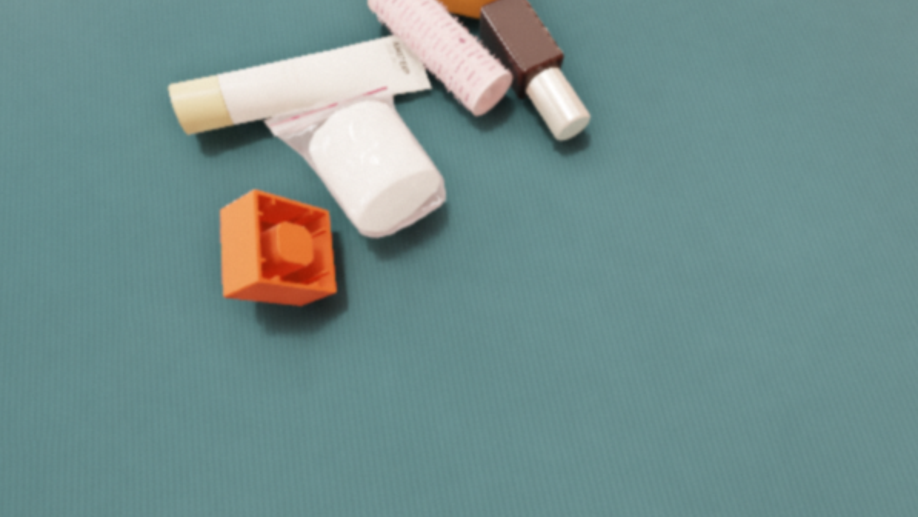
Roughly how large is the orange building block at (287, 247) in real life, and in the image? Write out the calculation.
Real size: about 3.7 cm
Edge pixels: (221, 249), (331, 246)
Size in the image = sqrt((331 - 221)^2 + (249 - 246)^2) = 110 px
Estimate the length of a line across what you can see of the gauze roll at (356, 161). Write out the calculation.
Real size: about 3.5 cm
Edge pixels: (323, 181), (408, 130)
Size in the image = sqrt((408 - 323)^2 + (181 - 130)^2) = 99 px
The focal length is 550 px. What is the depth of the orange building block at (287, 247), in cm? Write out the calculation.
Distance = focal length * real size / size in the image = 550 * 3.7 / 110 = 18.5 cm
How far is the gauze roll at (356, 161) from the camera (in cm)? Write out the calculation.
Distance = focal length * real size / size in the image = 550 * 3.5 / 99 = 19.4 cm
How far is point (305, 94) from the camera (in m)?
0.217
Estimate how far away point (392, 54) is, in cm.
23.1
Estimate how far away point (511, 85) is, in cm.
23.1
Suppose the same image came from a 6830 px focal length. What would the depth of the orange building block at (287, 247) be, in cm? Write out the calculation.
Distance = focal length * real size / size in the image = 6830 * 3.7 / 110 = 229.7 cm
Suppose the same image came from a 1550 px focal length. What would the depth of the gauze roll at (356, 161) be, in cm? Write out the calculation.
Distance = focal length * real size / size in the image = 1550 * 3.5 / 99 = 54.8 cm
